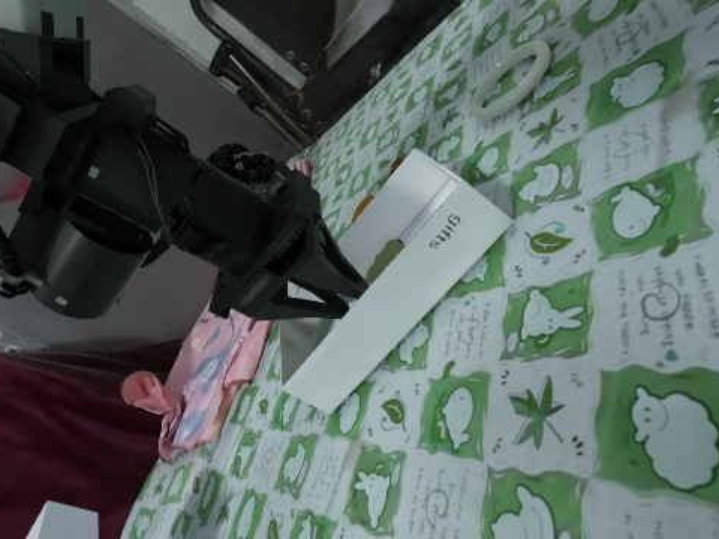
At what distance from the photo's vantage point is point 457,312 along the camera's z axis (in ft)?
0.90

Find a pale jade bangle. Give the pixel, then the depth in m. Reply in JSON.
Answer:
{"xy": [529, 50], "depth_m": 0.354}

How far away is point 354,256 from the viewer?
1.204 feet

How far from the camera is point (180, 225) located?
25.0 centimetres

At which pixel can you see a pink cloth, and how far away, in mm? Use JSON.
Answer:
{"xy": [186, 393], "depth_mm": 604}

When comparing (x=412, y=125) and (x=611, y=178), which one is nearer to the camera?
(x=611, y=178)

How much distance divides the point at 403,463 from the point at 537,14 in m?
0.40

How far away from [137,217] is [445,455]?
0.708 ft

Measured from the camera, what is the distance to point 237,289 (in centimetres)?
27.0

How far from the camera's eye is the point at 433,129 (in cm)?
44.4

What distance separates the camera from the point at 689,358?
16.4cm

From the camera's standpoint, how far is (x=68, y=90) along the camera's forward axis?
0.715ft

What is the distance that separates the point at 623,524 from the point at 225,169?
27.1cm

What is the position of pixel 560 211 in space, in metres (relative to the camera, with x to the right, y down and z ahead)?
(0.112, -0.032, 0.250)

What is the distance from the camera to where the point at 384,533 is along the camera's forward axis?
22.6 cm

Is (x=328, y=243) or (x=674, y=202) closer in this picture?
(x=674, y=202)

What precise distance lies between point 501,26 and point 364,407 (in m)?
0.40

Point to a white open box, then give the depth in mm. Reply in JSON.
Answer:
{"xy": [429, 256], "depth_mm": 273}

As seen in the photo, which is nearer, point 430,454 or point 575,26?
point 430,454

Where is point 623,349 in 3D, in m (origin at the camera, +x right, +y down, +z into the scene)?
(0.106, 0.033, 0.183)
